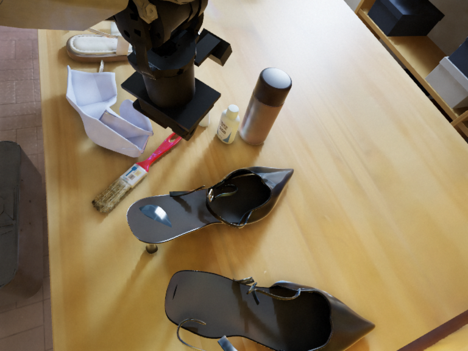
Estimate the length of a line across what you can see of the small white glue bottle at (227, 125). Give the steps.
Real size ≈ 3.2 cm
Endpoints: (218, 123), (237, 129)
Apparent size = √((237 - 218)² + (129 - 123)²) = 20 px
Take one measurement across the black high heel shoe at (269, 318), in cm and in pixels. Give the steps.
Real size ≈ 6.9 cm
Endpoints: (266, 347), (273, 284)
Apparent size = √((273 - 266)² + (347 - 284)²) = 63 px
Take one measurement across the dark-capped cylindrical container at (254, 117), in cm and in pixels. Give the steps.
Real size ≈ 4.8 cm
Endpoints: (244, 113), (272, 125)
Apparent size = √((272 - 244)² + (125 - 113)²) = 30 px
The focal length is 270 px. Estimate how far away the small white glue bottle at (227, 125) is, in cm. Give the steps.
Distance = focal length · real size / apparent size = 270 · 3.2 / 20 = 43.2 cm
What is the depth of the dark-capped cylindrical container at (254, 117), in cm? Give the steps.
Distance = focal length · real size / apparent size = 270 · 4.8 / 30 = 43.2 cm
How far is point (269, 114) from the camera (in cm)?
40.3
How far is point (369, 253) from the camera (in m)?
0.410
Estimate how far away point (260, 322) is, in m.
0.296
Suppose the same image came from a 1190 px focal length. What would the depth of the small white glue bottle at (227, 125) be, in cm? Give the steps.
Distance = focal length · real size / apparent size = 1190 · 3.2 / 20 = 190.4 cm
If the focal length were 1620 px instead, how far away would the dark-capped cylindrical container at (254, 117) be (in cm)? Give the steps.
Distance = focal length · real size / apparent size = 1620 · 4.8 / 30 = 259.2 cm
